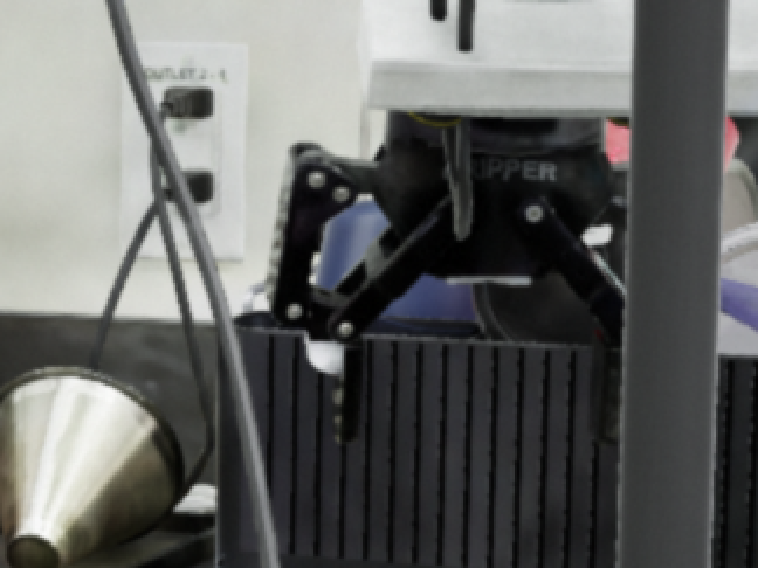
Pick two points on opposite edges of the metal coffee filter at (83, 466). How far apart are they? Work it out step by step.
True span: about 9.2 cm
Opposite edges: (55, 367), (107, 549)
Apparent span = sqrt((107 - 55)^2 + (549 - 367)^2) = 189 px
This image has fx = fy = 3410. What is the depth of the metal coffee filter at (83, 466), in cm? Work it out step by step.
Distance from the camera = focal length * true span / apparent span = 3410 * 9.2 / 189 = 166.0 cm
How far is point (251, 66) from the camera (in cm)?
182.9
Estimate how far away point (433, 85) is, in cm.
107.0
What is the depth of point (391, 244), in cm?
120.5
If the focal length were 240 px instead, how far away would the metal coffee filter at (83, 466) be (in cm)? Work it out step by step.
Distance from the camera = focal length * true span / apparent span = 240 * 9.2 / 189 = 11.7 cm
